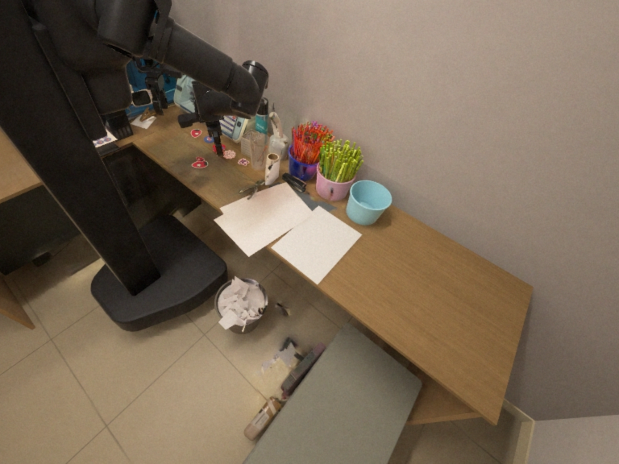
pixel (388, 457) ↔ the pale blue bucket at (371, 196) distance (centimeters): 94.2
measured distance the tall clear cup at (259, 142) to the white paper sheet at (258, 232) (centimeters): 43.5
distant one of the white paper sheet at (258, 232), the tall clear cup at (259, 142): tall clear cup
